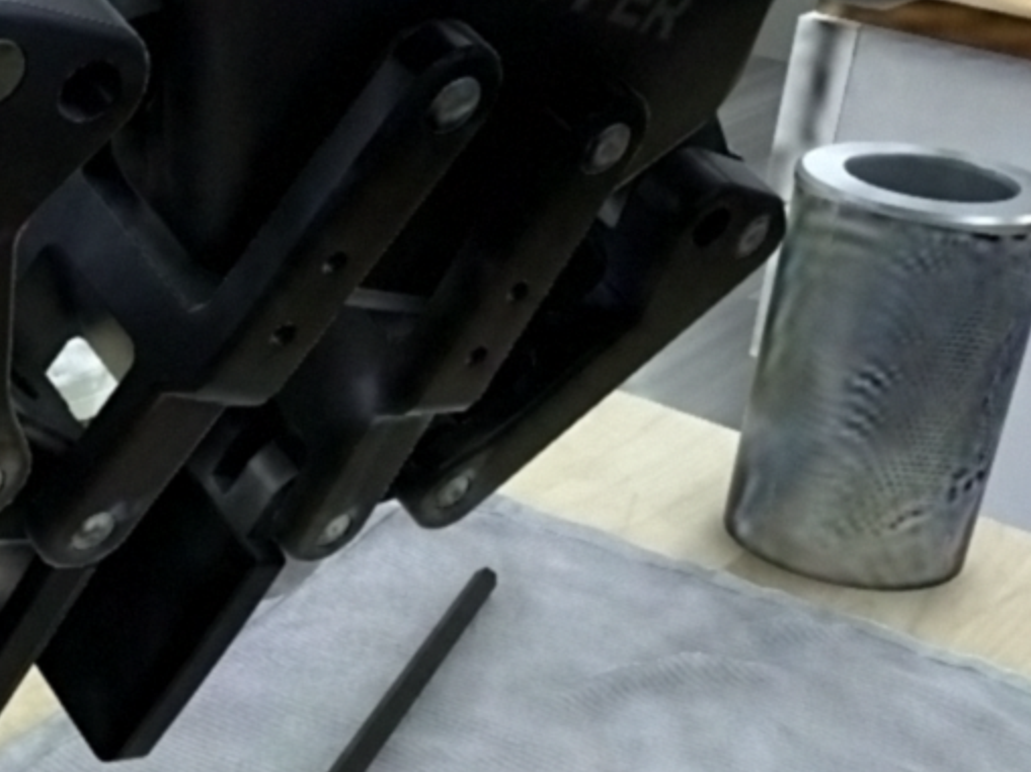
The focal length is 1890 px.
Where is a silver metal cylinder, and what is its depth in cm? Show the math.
Pixel: (833, 499)
Opposite edges: (849, 587), (939, 148)
Apparent size = sqrt((939 - 849)^2 + (587 - 148)^2) = 448 px
True size ≈ 17.2 cm
Distance from the camera = focal length * true size / apparent size = 1890 * 17.2 / 448 = 72.6 cm
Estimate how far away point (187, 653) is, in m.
0.230
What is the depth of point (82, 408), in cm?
79.3
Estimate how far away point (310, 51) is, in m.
0.164
